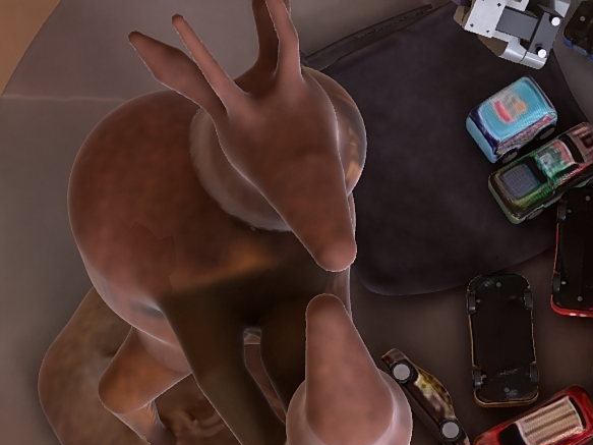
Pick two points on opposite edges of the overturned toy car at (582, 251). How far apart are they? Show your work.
Real size ≈ 6.9 cm
Edge pixels: (578, 315), (587, 188)
Apparent size = √((587 − 578)² + (315 − 188)²) = 127 px
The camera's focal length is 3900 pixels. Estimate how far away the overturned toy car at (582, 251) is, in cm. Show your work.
Depth = focal length × real size / apparent size = 3900 × 6.9 / 127 = 211.9 cm
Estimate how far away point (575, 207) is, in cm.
204.9
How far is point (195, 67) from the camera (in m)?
1.590
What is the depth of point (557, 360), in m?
2.045
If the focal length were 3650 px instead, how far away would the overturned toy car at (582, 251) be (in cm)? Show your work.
Depth = focal length × real size / apparent size = 3650 × 6.9 / 127 = 198.3 cm
